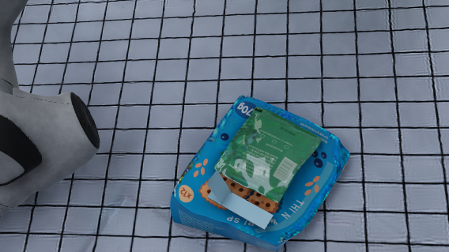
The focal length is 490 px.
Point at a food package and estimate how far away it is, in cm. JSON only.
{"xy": [272, 152], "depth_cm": 56.9}
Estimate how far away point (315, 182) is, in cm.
58.6
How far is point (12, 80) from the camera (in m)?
0.496
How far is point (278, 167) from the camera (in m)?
0.561
